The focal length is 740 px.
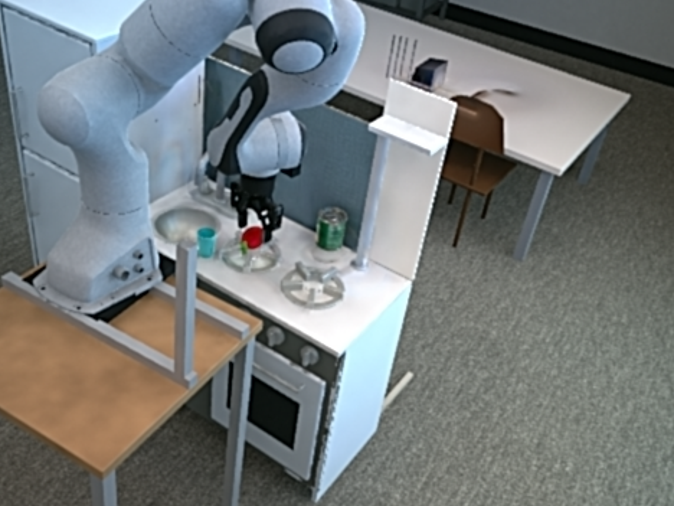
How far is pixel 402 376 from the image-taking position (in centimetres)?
207.6

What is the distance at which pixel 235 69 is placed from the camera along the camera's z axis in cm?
166.9

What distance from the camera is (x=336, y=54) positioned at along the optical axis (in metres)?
1.064

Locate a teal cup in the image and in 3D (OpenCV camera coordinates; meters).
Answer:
(205, 234), at (-0.282, -0.040, 1.583)

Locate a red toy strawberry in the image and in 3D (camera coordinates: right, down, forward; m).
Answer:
[246,242], at (-0.192, -0.022, 1.578)

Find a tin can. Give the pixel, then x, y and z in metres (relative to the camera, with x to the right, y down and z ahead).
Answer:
(334,222), at (-0.005, -0.066, 1.622)

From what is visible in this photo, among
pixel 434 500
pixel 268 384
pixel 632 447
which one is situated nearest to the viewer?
pixel 268 384

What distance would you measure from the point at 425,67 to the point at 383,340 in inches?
52.33

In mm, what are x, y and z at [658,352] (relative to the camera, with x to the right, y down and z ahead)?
(996, 307, 2303)

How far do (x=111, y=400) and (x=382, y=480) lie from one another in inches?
34.99

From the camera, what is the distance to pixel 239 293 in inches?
59.29

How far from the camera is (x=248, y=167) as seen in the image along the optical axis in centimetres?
131.9

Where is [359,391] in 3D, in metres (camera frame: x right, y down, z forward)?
(0.049, 0.304, 1.629)

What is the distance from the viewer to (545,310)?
2396 millimetres

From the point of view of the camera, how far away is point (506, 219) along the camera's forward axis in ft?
9.201

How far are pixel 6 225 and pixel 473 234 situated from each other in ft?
5.238

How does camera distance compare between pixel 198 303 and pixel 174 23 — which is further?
pixel 198 303

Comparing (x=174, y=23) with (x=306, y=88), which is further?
(x=306, y=88)

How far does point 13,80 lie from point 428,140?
89.9 cm

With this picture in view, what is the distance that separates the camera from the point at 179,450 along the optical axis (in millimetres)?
1782
